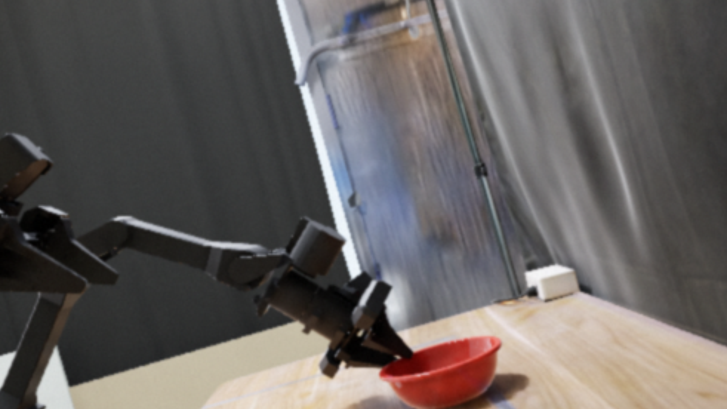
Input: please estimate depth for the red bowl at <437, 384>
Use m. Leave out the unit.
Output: 0.98
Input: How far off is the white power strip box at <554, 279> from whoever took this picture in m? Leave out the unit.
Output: 1.51
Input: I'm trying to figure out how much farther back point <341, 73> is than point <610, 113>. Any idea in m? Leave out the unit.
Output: 1.78
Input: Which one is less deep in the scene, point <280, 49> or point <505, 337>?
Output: point <505, 337>
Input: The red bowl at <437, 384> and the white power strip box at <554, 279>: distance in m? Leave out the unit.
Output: 0.61
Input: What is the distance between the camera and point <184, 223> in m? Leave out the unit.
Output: 2.81
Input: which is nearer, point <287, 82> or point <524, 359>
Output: point <524, 359>
